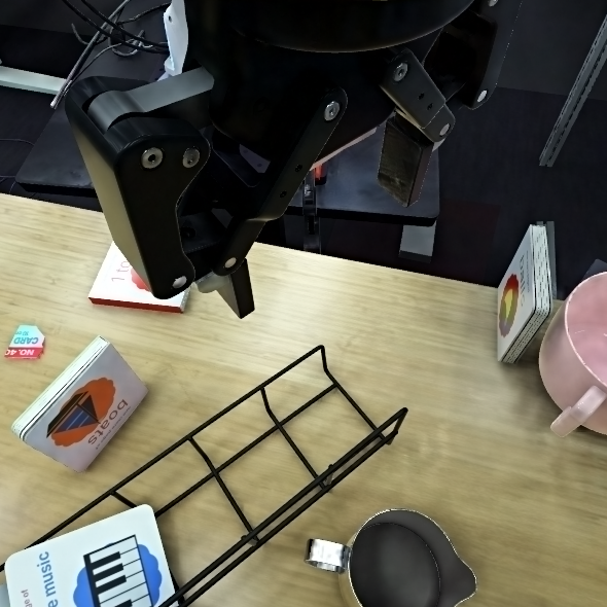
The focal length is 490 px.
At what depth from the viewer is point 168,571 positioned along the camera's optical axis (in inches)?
14.40

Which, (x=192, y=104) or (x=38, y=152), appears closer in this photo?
(x=192, y=104)

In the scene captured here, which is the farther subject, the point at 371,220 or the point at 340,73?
the point at 371,220

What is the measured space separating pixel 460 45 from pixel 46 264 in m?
0.51

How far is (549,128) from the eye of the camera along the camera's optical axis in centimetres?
176.1

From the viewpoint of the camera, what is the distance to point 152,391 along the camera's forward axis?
0.46m

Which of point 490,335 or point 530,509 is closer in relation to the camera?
point 530,509

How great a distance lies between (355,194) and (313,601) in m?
0.48

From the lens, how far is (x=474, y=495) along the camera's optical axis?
404mm

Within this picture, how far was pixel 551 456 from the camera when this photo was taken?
16.45 inches

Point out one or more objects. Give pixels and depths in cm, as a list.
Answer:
- booklet [66,438]: 38.4 cm
- black wire rack [189,584]: 28.0 cm
- small steel pitcher [388,580]: 37.3 cm

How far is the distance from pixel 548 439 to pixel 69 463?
40.5 cm

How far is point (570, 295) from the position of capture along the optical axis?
398 mm

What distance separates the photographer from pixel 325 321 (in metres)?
0.50

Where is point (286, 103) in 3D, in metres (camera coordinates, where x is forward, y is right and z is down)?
(0.125, -0.004, -0.052)

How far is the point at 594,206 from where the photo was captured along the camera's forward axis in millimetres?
1554

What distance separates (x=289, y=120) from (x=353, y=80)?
0.02 metres

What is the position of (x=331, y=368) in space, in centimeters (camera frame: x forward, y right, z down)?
(46.9, 2.7, 6.3)
